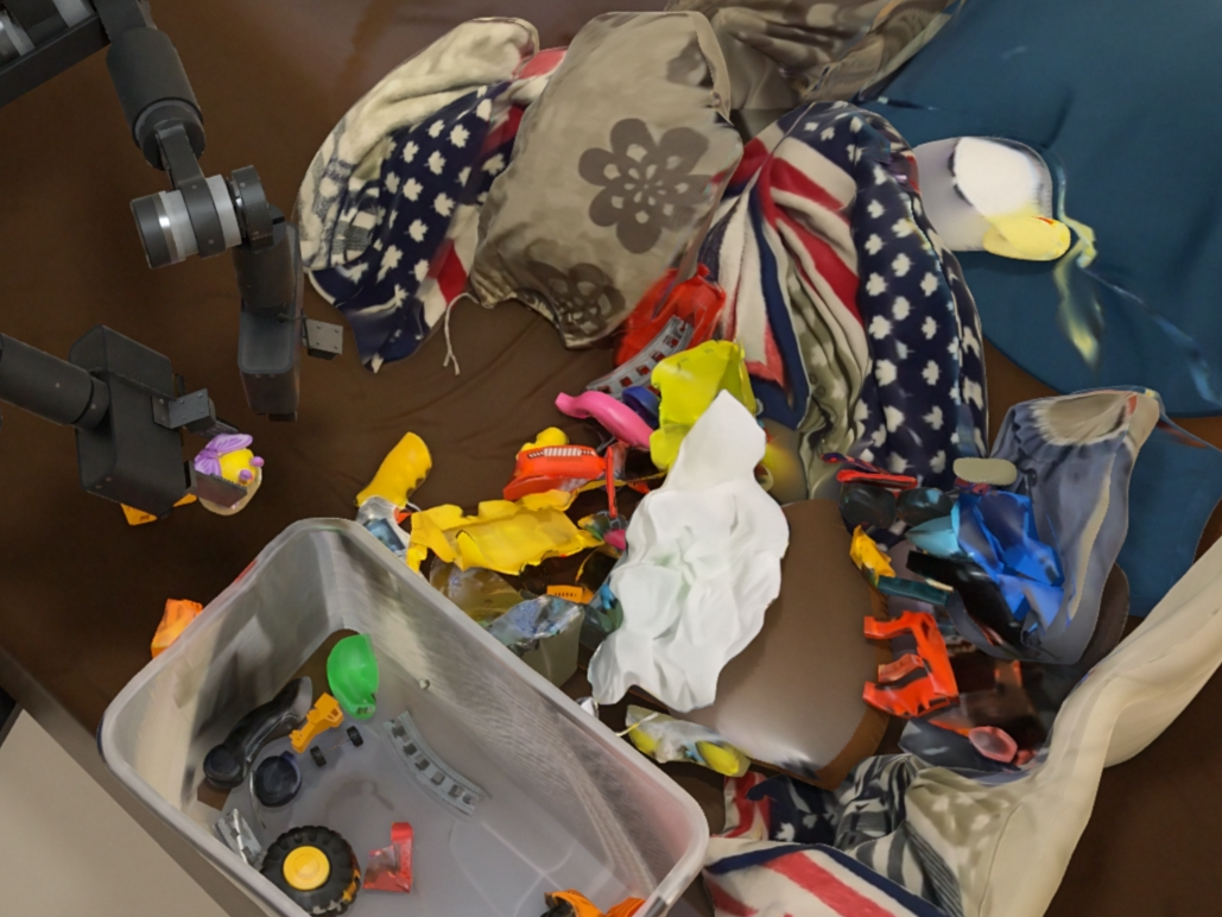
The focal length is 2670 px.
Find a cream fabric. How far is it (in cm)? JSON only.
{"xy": [993, 868], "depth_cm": 210.9}
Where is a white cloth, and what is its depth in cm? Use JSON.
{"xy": [709, 608], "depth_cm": 225.2}
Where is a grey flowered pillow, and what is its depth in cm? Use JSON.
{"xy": [607, 184], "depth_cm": 243.0}
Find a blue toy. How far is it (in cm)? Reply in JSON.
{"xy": [1006, 524], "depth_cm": 223.7}
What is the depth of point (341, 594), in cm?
236.1
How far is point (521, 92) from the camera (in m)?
2.554
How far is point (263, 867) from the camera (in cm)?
227.7
